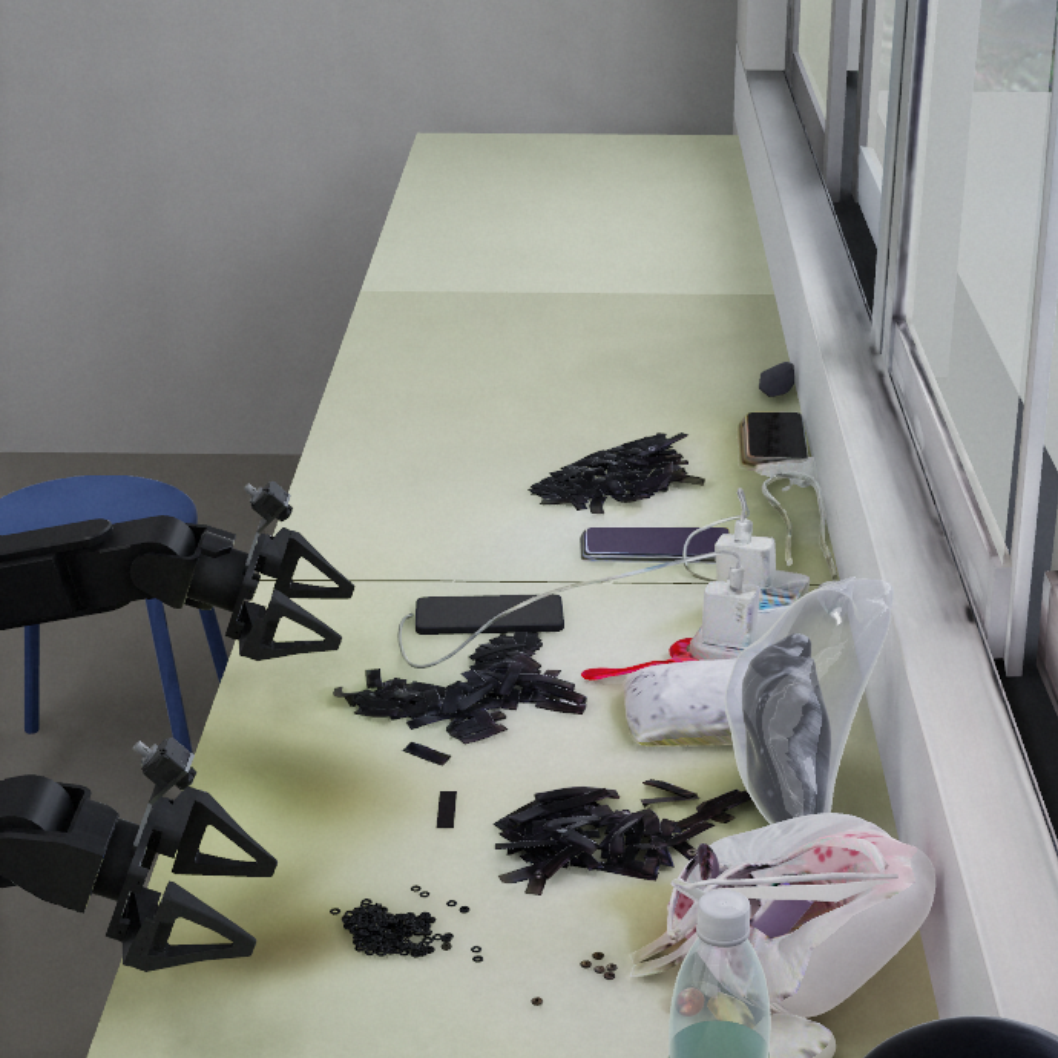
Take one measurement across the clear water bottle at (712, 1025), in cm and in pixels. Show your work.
Real size ~ 6.4 cm
Endpoints: (668, 1024), (771, 1027)
Apparent size = sqrt((771 - 668)**2 + (1027 - 1024)**2) = 103 px
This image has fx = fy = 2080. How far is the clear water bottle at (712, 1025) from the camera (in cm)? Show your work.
Distance from the camera = focal length * real size / apparent size = 2080 * 6.4 / 103 = 129.2 cm
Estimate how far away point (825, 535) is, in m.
2.305
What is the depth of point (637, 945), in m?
1.609
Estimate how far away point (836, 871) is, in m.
1.550
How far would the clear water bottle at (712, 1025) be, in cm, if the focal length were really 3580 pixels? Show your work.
Distance from the camera = focal length * real size / apparent size = 3580 * 6.4 / 103 = 222.4 cm
